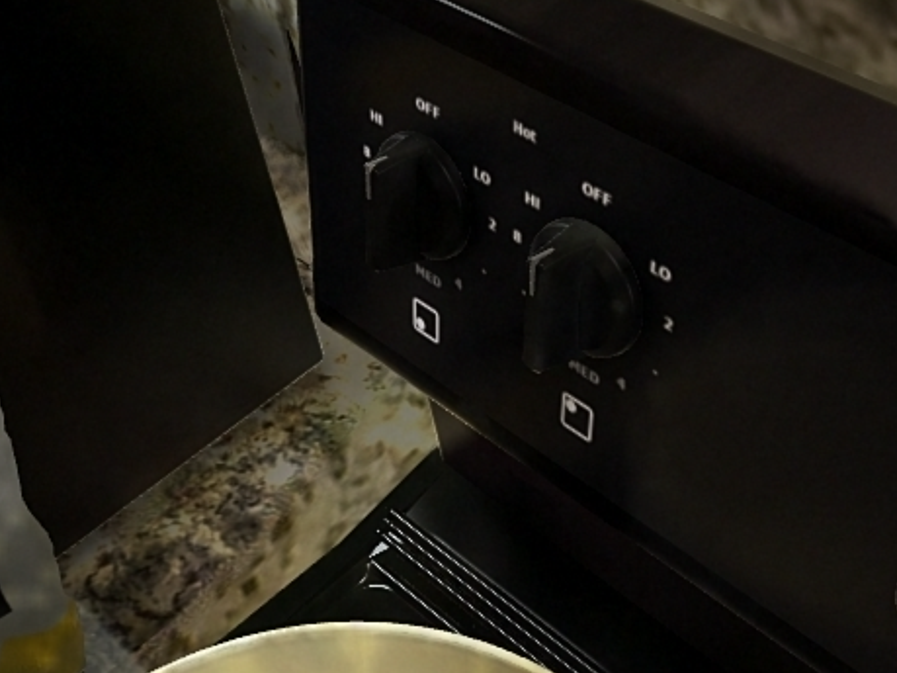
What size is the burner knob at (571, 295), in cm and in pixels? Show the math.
True size ≈ 3.3 cm
Opposite edges: (525, 294), (642, 299)
Size in the image = sqrt((642 - 525)^2 + (299 - 294)^2) = 117 px
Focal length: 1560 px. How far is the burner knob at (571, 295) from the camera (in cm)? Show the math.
Depth = focal length * true size / size in the image = 1560 * 3.3 / 117 = 44.0 cm
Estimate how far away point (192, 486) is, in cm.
81.4
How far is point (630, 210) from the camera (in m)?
0.437
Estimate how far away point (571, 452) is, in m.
0.506
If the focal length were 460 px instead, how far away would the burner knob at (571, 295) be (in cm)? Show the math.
Depth = focal length * true size / size in the image = 460 * 3.3 / 117 = 13.0 cm
